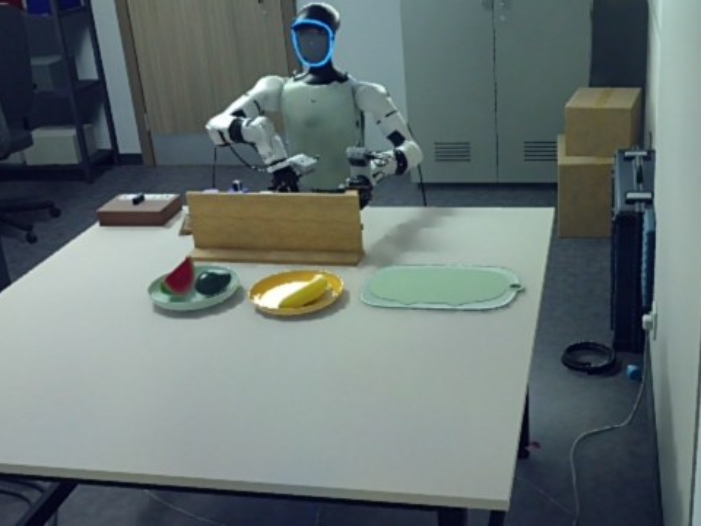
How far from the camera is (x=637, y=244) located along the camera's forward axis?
9.656 feet

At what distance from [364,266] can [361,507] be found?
0.74 m

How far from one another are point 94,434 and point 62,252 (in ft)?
2.99

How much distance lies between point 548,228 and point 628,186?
1.05 meters

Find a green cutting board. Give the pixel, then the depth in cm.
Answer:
[498,287], 193.4 cm

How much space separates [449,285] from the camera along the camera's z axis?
196.3cm

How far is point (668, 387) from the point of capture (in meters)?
2.09

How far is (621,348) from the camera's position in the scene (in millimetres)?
3103

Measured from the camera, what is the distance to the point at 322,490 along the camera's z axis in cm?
137.4

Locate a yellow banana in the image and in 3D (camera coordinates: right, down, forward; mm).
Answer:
(322, 285), at (-59, 47, 1964)

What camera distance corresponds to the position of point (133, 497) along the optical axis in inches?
103.45

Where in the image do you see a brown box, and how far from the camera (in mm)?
(140, 205), 2518 mm

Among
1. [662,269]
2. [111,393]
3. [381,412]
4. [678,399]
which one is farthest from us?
[662,269]

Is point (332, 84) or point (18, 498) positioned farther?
point (18, 498)

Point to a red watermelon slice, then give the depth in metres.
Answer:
[184, 284], 2.042 metres

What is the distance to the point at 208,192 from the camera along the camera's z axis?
7.402 ft

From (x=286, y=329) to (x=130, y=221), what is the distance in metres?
0.81

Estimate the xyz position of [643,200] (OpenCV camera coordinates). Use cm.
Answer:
(93.7, -19.9, 296.8)

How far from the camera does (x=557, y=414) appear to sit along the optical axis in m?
2.81

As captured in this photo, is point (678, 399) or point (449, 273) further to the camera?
point (449, 273)

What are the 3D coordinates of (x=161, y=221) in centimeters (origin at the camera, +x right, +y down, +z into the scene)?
(-49.1, -10.8, 247.0)

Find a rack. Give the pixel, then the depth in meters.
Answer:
[288, 231], 2.187 meters
